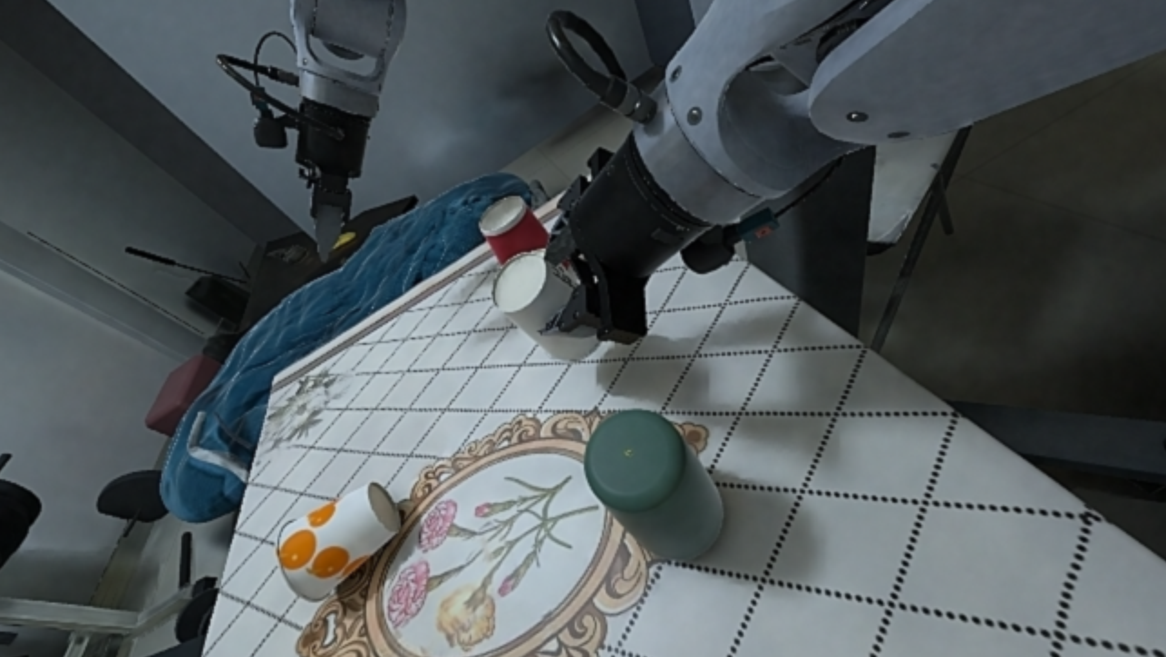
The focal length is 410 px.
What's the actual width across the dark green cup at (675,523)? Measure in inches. 2.4
